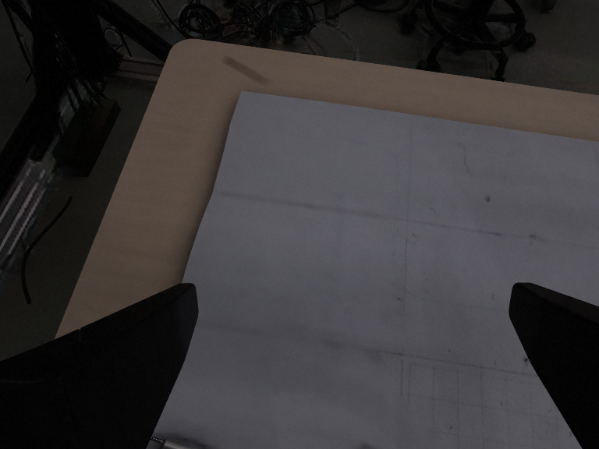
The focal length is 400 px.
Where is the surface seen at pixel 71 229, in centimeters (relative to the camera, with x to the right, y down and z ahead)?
(-61.4, 1.4, 106.7)

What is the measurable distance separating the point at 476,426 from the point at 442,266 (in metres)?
0.13

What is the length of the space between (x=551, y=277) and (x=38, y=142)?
126.5 cm

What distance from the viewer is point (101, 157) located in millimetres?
1163

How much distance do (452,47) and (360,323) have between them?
1.36 m

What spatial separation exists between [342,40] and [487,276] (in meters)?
1.24

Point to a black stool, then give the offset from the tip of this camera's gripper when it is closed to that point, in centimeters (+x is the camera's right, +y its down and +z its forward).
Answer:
[476,16], offset (56.7, -70.2, 118.7)

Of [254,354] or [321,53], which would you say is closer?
[254,354]

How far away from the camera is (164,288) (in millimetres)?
367

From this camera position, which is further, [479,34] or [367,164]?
[479,34]

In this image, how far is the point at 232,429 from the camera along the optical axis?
11.98 inches

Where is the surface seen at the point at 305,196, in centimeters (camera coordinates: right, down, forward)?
(0.6, -2.7, 39.1)

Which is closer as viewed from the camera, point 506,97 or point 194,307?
point 194,307

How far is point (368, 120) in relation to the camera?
434mm

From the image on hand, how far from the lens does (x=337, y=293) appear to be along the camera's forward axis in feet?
1.15

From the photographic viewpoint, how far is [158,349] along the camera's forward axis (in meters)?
0.09

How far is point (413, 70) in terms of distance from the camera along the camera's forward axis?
1.620 ft

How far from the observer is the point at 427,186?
401 mm
